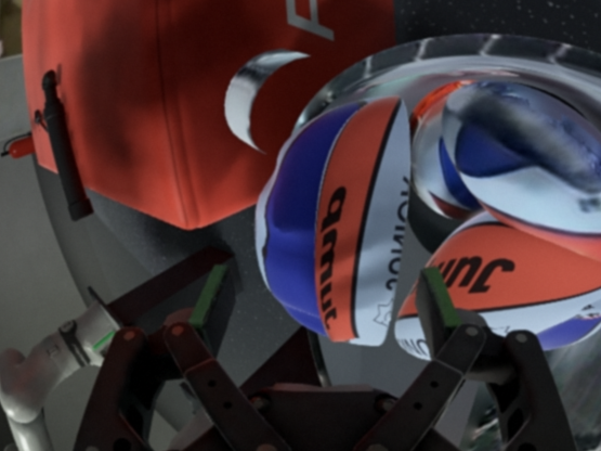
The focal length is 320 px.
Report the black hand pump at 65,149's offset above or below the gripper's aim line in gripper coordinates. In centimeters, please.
2.4 cm up
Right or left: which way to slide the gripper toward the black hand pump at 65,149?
left
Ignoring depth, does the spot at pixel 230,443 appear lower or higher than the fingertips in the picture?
lower
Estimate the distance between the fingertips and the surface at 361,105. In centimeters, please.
8.6 cm
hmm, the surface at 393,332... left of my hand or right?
right
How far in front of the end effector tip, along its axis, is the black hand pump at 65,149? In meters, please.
0.192 m
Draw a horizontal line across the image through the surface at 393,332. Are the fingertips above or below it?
above
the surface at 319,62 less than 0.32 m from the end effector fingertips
yes
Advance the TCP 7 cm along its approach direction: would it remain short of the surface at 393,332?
yes
